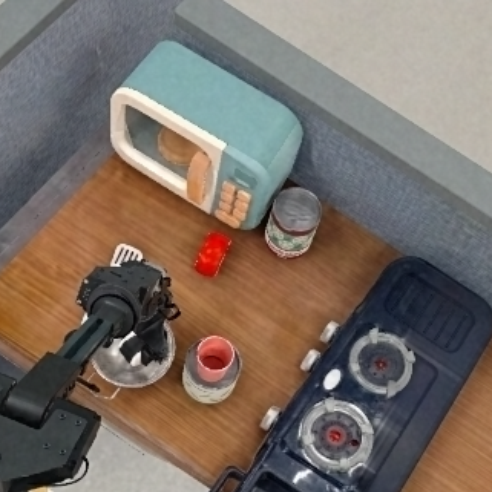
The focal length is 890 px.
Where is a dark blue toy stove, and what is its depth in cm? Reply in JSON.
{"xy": [351, 486], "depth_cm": 100.2}
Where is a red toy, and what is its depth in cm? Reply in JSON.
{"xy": [206, 258], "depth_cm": 110.0}
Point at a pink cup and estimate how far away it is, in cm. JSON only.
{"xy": [218, 356], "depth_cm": 103.0}
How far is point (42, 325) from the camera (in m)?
1.061
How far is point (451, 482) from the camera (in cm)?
106.8
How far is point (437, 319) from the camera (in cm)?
110.3
